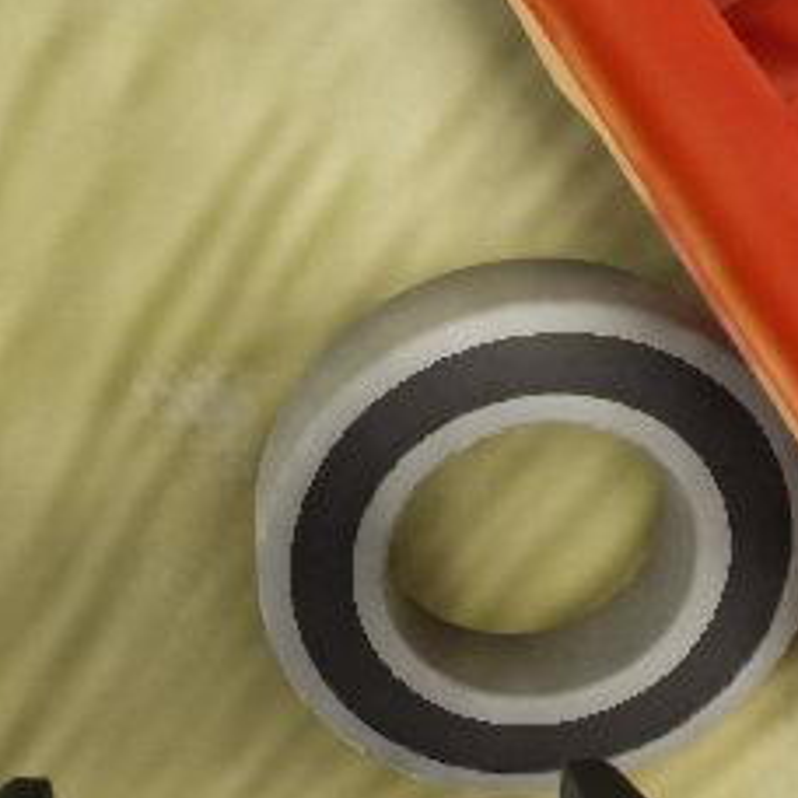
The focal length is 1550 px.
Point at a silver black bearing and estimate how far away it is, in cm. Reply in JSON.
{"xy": [435, 376], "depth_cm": 14.2}
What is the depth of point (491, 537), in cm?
16.3
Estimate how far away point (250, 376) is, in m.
0.155
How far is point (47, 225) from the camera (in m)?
0.148
